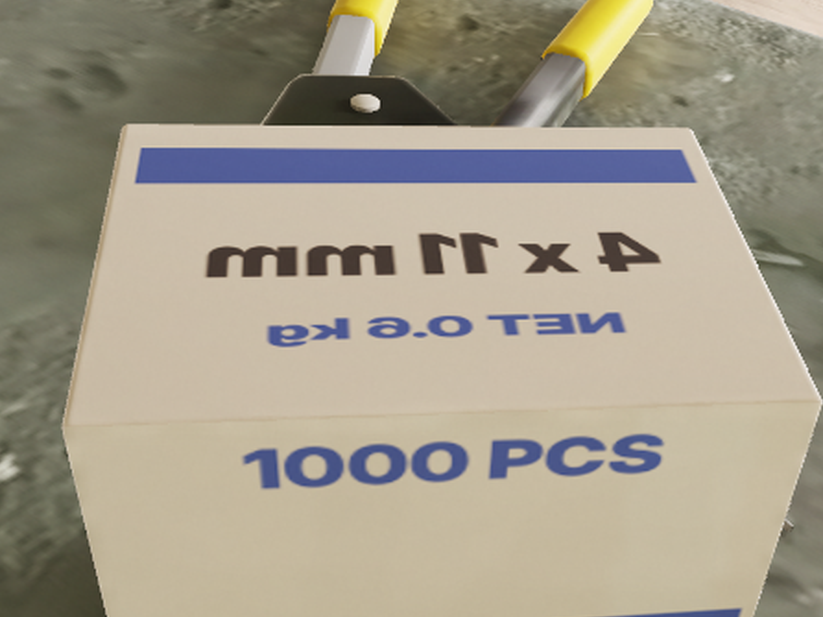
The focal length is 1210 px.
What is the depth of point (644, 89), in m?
0.50
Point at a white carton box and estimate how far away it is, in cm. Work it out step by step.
Position in the image: (541, 390)
Edge pixels: (72, 471), (798, 476)
Span in the image = sqrt((798 - 72)^2 + (476 - 471)^2) = 726 px
True span ≈ 11.4 cm
Distance = focal length * true span / span in the image = 1210 * 11.4 / 726 = 19.0 cm
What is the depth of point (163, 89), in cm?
46.7
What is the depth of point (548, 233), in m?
0.22
